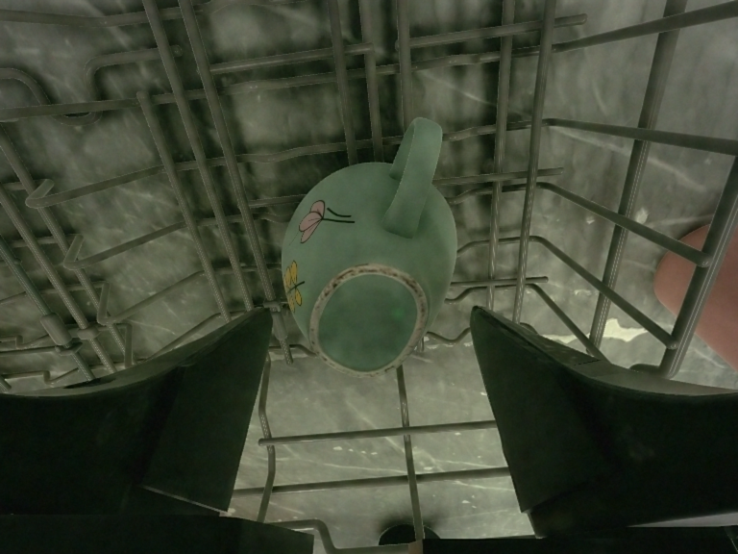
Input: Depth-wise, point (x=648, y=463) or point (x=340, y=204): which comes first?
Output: Point (x=648, y=463).
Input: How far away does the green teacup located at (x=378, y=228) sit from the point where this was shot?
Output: 0.122 metres.
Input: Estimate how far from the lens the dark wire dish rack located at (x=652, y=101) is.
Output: 0.106 metres.
